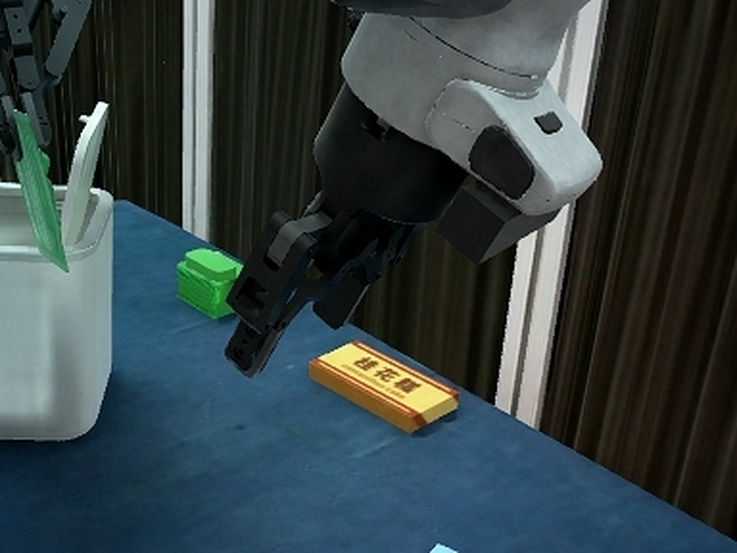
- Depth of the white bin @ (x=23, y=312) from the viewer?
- 77.3 cm
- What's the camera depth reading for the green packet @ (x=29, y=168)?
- 63.7 cm
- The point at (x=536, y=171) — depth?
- 45.3 cm
